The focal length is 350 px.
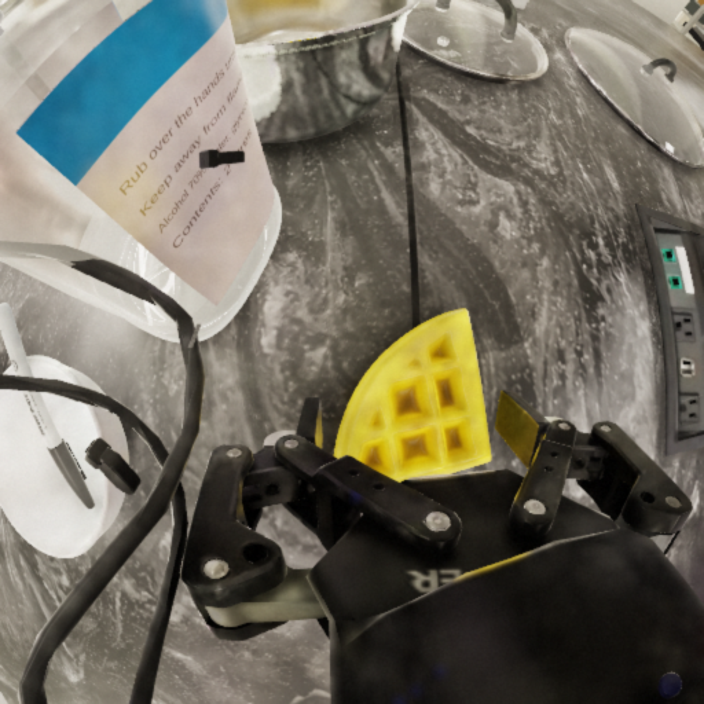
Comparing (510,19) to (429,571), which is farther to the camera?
(510,19)

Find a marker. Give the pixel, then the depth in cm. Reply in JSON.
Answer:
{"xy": [15, 354], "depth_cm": 12.8}

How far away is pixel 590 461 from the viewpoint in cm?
11.2

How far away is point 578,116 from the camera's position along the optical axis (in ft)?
0.771

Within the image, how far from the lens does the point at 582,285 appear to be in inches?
8.25

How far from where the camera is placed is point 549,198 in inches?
8.58

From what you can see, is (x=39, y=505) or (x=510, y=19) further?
(x=510, y=19)

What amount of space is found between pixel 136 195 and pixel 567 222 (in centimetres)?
26.5

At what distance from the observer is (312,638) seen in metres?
0.172

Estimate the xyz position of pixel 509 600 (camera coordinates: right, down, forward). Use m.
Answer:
(0.020, 0.032, 0.034)

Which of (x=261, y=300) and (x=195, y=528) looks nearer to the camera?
(x=195, y=528)

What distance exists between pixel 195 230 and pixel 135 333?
0.122m

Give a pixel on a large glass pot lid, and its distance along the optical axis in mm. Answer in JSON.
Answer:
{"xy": [663, 129], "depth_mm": 219}

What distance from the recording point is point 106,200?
0.211 ft

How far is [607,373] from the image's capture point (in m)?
0.202

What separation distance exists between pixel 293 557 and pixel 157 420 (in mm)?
115

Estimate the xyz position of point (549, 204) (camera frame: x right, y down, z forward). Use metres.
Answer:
(0.146, -0.110, 0.217)

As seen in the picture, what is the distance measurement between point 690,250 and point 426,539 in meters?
0.385

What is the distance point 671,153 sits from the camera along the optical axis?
0.227 metres
